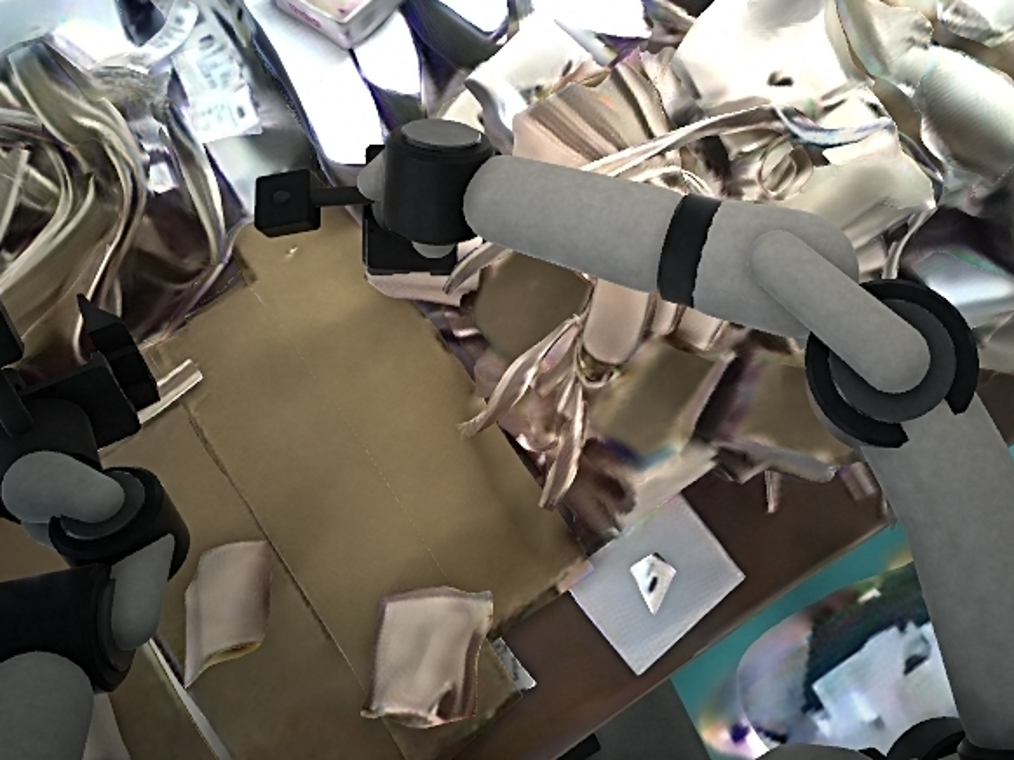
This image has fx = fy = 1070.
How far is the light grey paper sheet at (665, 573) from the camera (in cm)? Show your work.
True size: about 12.7 cm
Edge pixels: (598, 629), (713, 535)
Apparent size = sqrt((713 - 598)^2 + (629 - 535)^2) = 149 px
Distance from the camera = focal length * true size / apparent size = 1070 * 12.7 / 149 = 91.2 cm
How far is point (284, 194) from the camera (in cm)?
75.7
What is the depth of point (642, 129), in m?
0.794
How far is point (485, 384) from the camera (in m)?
0.864
